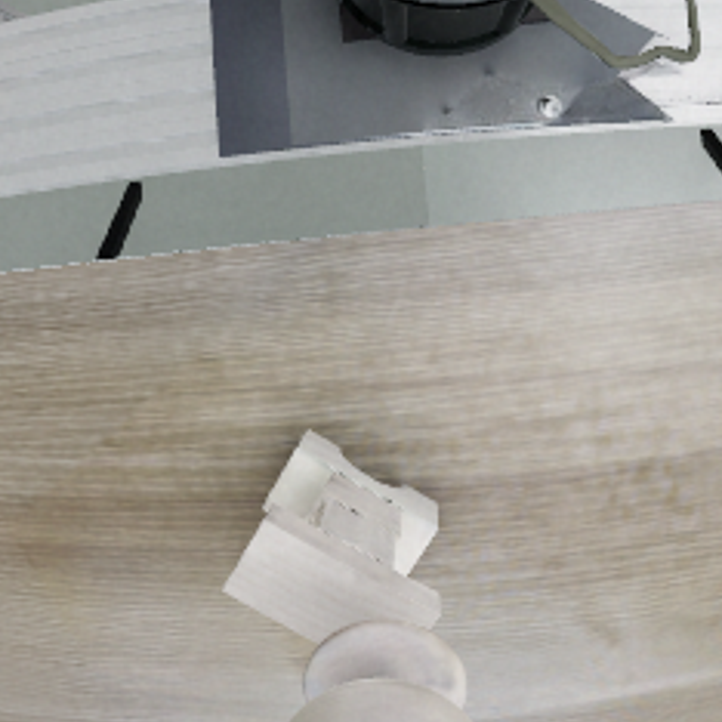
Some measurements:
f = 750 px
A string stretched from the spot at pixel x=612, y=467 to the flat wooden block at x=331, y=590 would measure 5.9 in.
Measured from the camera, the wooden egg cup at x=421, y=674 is 6.9 in away.
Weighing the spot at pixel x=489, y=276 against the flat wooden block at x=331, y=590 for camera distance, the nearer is the flat wooden block at x=331, y=590.
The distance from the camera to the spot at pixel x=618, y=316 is 11.8 in.
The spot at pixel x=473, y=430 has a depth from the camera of 12.2 in.
